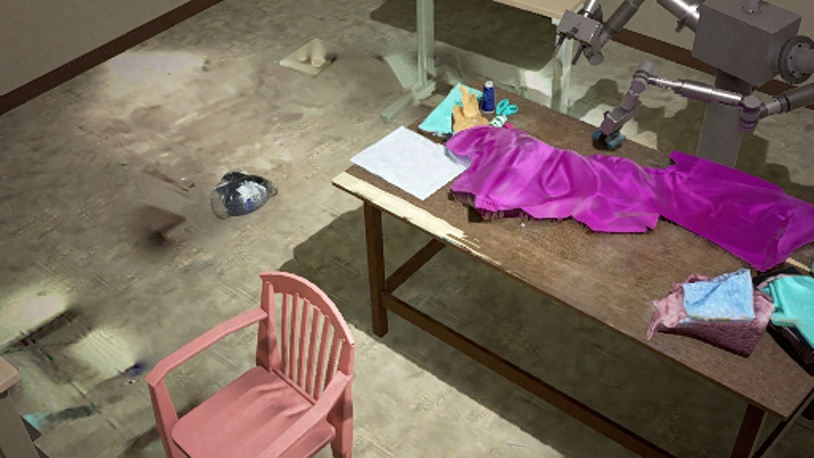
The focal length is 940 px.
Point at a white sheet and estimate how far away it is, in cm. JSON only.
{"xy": [393, 159], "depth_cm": 338.1}
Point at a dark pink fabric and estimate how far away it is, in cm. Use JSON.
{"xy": [746, 341], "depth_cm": 259.6}
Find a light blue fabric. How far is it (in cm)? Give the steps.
Pixel: (725, 304)
Edge pixels: (683, 299), (753, 294)
Size in the image = √((753 - 683)² + (299 - 294)²) = 70 px
True size ≈ 18.5 cm
Depth = focal length × true size / size in the image = 940 × 18.5 / 70 = 248.4 cm
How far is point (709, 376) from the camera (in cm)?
260.3
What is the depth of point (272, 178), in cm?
463.1
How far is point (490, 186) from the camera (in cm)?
309.3
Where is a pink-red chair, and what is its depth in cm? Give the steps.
Pixel: (237, 431)
Edge pixels: (155, 364), (352, 364)
Size in the image = 352 - 155 = 197 px
True size ≈ 62.0 cm
Depth = focal length × true size / size in the image = 940 × 62.0 / 197 = 295.8 cm
